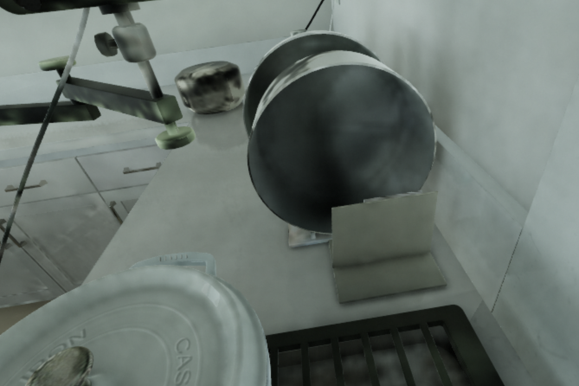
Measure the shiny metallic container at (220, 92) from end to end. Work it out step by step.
Real size ≈ 23.8 cm
Edges: (180, 95), (242, 80)
Size in the image = √((242 − 180)² + (95 − 80)²) = 64 px
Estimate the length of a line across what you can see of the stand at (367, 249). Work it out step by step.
Real size ≈ 14.0 cm
Edges: (360, 203), (376, 297)
Size in the image = √((376 − 360)² + (297 − 203)²) = 95 px
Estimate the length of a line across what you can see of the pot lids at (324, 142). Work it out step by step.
Real size ≈ 29.0 cm
Edges: (251, 179), (421, 94)
Size in the image = √((421 − 251)² + (179 − 94)²) = 190 px
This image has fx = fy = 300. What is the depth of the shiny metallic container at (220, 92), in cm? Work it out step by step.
Depth = focal length × real size / size in the image = 300 × 23.8 / 64 = 111.6 cm
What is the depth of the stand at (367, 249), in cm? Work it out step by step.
Depth = focal length × real size / size in the image = 300 × 14.0 / 95 = 44.2 cm
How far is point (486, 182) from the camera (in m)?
0.384
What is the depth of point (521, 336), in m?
0.345
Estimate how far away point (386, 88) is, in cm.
51.9
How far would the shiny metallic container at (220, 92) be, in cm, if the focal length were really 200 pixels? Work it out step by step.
Depth = focal length × real size / size in the image = 200 × 23.8 / 64 = 74.4 cm
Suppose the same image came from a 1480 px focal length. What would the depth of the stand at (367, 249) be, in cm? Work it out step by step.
Depth = focal length × real size / size in the image = 1480 × 14.0 / 95 = 218.1 cm
